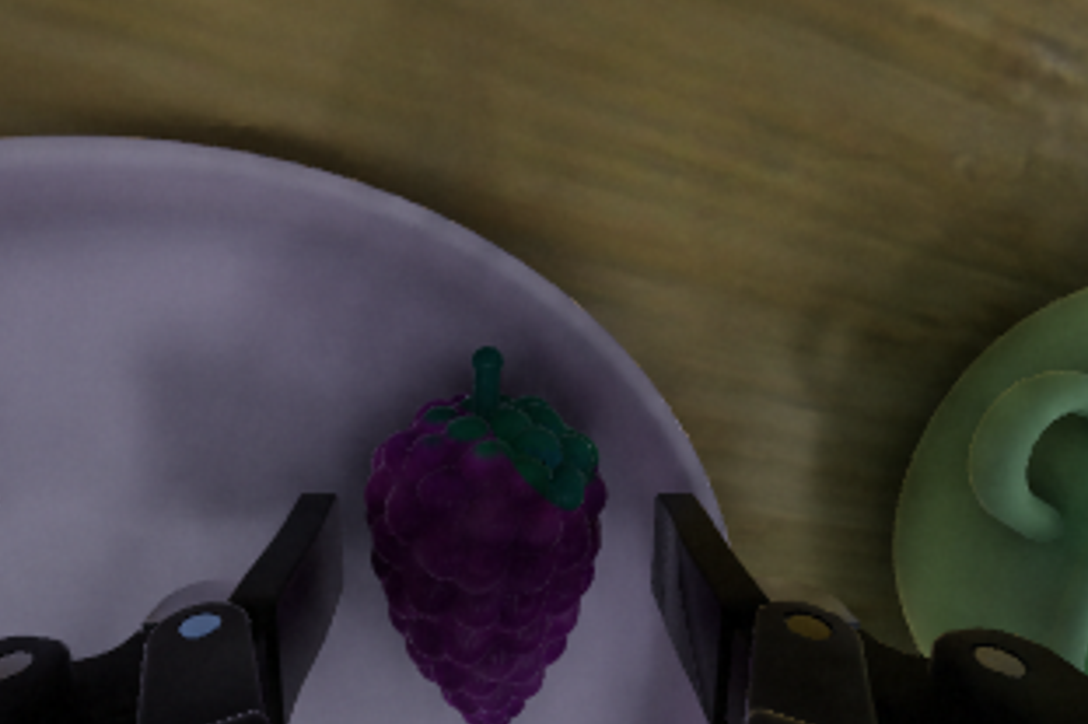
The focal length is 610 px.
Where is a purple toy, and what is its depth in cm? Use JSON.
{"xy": [474, 547], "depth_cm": 9.8}
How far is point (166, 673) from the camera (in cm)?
6.7
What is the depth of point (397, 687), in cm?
14.7
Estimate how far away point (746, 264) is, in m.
0.15
